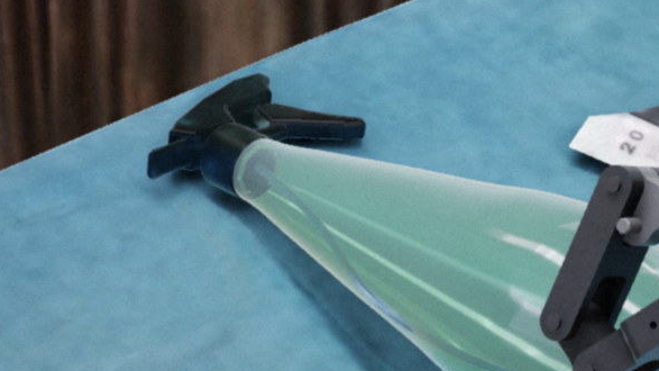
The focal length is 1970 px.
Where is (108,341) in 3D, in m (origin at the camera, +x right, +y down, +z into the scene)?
(-0.092, 0.065, 0.820)

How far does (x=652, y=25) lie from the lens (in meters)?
1.026

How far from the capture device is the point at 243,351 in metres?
0.818

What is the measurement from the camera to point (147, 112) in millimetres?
949

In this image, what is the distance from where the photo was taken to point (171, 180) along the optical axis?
907mm

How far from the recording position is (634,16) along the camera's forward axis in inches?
40.64

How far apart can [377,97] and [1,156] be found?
38.1 cm

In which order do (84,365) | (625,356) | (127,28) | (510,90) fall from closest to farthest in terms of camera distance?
(625,356) → (84,365) → (510,90) → (127,28)

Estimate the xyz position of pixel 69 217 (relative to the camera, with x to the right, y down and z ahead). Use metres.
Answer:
(-0.117, 0.014, 0.883)

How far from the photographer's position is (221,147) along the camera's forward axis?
0.881 m

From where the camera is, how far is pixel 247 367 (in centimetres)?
81.1

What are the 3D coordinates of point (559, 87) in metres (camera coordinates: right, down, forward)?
(0.115, -0.049, 0.978)

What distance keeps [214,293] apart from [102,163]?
106mm

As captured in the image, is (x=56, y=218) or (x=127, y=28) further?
(x=127, y=28)

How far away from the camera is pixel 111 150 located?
3.031 feet

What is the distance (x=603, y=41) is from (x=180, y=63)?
1.013 ft

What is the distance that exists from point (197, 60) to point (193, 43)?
1.3 centimetres

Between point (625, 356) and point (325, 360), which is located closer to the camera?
point (625, 356)

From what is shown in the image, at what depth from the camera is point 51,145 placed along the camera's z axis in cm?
125.8

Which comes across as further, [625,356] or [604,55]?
[604,55]

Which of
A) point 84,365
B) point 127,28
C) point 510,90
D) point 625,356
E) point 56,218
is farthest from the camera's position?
point 127,28

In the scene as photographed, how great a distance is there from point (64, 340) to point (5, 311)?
0.103 ft

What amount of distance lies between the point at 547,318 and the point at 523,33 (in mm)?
424
